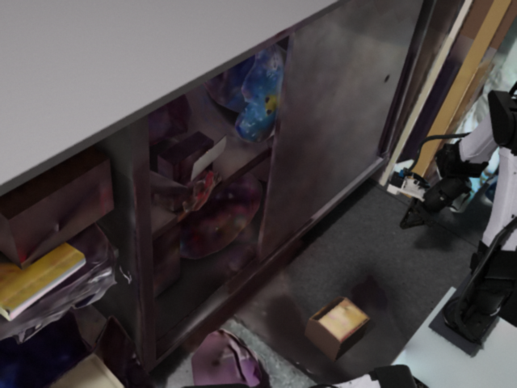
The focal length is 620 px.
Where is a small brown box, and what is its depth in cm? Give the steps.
Location: (335, 328)
Edge pixels: (317, 346), (357, 307)
Apparent span = sqrt((357 - 317)^2 + (346 - 307)^2) = 56 px
Real span: about 13.7 cm
Depth = focal length * real span / apparent span = 620 * 13.7 / 56 = 151.7 cm
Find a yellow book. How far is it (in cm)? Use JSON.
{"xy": [58, 262], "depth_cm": 90.3}
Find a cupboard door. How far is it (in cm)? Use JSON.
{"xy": [326, 134], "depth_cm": 145.4}
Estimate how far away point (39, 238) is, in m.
0.876
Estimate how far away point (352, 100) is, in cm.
147.0
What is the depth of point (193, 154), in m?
1.106
